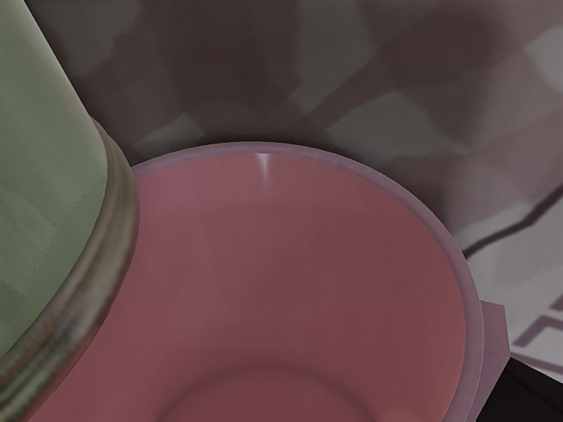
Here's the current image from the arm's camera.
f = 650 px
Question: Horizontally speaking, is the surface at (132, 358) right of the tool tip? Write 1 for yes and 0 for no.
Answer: 0

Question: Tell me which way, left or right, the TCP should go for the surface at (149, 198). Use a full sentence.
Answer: In the photo, the surface at (149, 198) is found to the left of the gripper.

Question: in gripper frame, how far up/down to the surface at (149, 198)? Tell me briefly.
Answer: Shift 3.6cm up.

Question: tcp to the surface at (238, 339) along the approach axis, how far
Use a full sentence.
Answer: Depth-wise, along the approach, the surface at (238, 339) lies in front of the fingers by 2.2cm.

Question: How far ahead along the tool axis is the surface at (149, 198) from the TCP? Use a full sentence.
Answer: Projected onto the approach axis, the distance from the fingertips to the surface at (149, 198) comes to 0.6cm.

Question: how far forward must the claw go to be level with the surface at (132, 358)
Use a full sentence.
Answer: Ignoring sideways offset, the surface at (132, 358) is ahead of the fingertips along the tool axis by 0.9cm.

